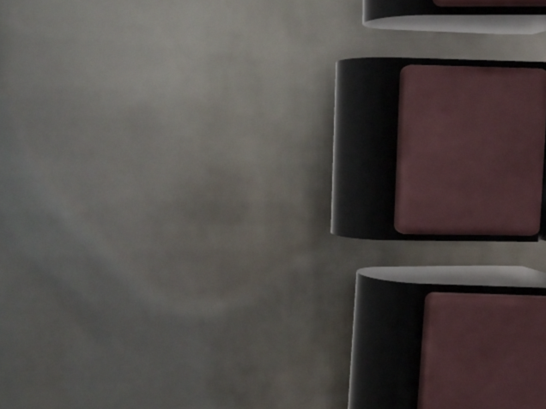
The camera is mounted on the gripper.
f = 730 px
<question>Estimate depth: the point at (390, 21). In inches, please. Digits only.</question>
<answer>4.1</answer>
<question>Range to the point at (505, 213), in inches? Digits only.</question>
<answer>4.1</answer>
<question>Based on this photo, what's the distance between the point at (375, 297) and the point at (384, 356), in inches? Digits only.</question>
<answer>0.3</answer>
